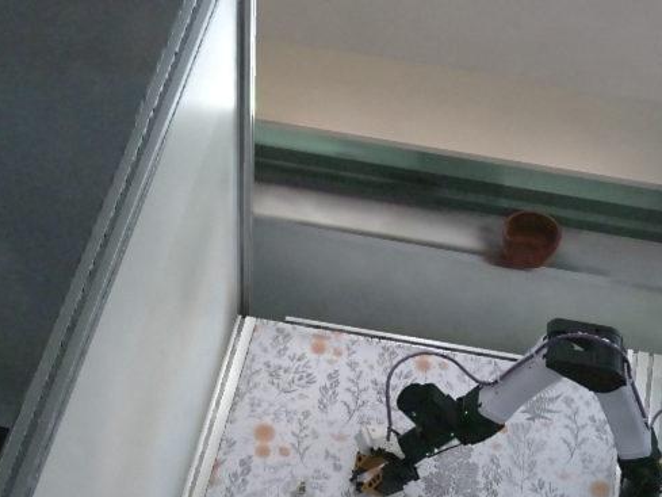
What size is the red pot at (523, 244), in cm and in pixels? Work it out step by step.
True span ≈ 11.4 cm
Edge pixels: (502, 239), (560, 239)
Apparent span = 560 − 502 = 58 px
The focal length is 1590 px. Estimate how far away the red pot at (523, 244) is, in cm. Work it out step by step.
Distance from the camera = focal length × true span / apparent span = 1590 × 11.4 / 58 = 312.5 cm
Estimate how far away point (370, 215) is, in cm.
310.6
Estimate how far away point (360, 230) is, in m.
3.081
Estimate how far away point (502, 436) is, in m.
2.890
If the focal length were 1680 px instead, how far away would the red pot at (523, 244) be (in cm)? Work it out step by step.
Distance from the camera = focal length × true span / apparent span = 1680 × 11.4 / 58 = 330.2 cm
